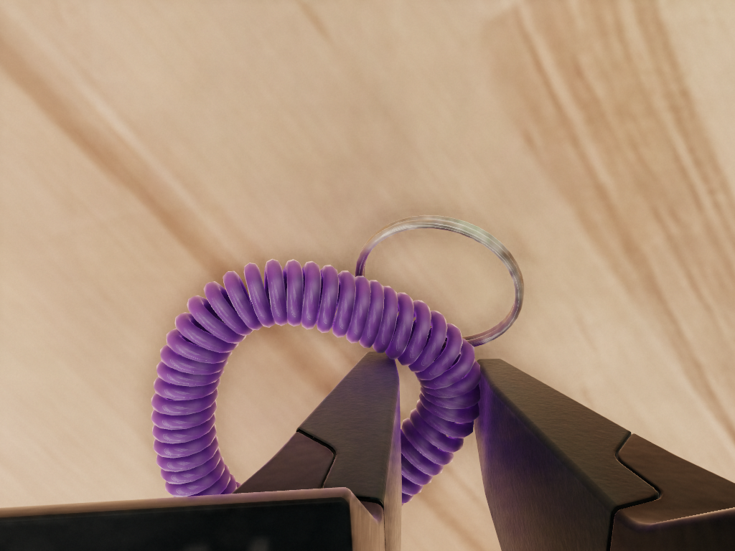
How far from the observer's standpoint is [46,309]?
0.130 metres

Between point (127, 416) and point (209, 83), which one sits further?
point (127, 416)

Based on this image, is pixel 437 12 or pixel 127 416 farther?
pixel 127 416

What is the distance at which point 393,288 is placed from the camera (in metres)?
0.130

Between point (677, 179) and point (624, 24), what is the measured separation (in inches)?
1.14

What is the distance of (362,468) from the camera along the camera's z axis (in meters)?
0.067

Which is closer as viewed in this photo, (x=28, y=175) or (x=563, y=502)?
(x=563, y=502)

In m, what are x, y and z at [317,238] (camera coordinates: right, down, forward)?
(-0.009, -0.007, 0.127)

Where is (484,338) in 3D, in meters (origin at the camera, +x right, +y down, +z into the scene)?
(0.018, 0.010, 0.105)

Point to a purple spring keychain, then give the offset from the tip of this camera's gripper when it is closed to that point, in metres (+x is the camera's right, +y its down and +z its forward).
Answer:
(186, 456), offset (-0.038, 0.008, -0.007)

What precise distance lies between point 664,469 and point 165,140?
92 mm

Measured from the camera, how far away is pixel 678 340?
0.135m

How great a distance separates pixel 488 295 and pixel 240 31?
6.4 cm

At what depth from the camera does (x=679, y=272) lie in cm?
13.0

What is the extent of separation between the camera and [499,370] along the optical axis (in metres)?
0.103

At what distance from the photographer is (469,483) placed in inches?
5.70

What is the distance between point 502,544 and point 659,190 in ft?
0.225

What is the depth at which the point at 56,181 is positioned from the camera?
0.122 m
